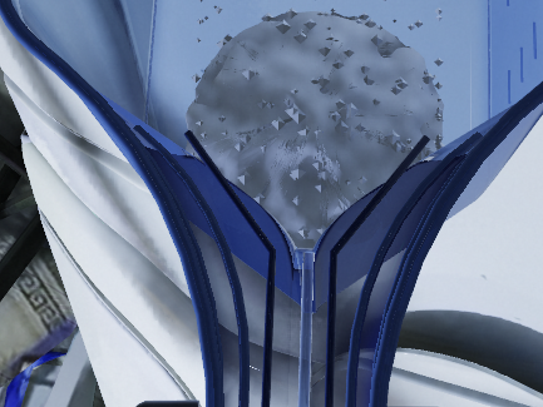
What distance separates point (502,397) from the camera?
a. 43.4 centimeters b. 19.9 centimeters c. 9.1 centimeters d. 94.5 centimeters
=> a
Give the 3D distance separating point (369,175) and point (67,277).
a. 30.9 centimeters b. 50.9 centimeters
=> b
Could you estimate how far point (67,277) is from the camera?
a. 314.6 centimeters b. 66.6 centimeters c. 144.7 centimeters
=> b
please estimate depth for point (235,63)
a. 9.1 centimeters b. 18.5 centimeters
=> b
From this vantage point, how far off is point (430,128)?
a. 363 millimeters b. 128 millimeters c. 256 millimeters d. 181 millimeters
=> d
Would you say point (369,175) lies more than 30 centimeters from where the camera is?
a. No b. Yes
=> a
